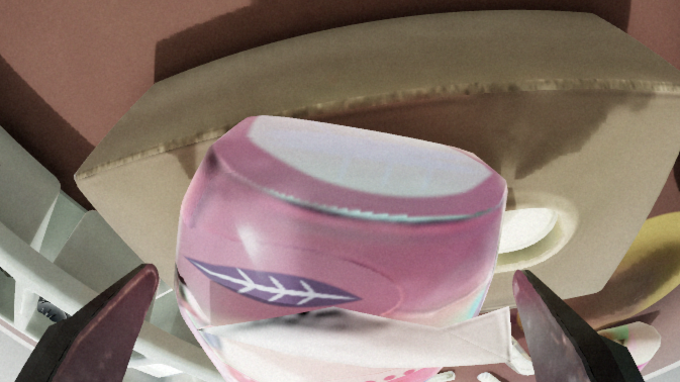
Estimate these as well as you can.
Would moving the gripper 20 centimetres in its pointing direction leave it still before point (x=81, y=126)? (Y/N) N
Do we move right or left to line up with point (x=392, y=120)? right
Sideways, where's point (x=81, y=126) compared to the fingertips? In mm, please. left: 182 millimetres
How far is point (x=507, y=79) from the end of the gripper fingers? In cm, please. 6.8 centimetres
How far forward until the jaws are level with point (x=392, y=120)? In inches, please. 0.4 inches
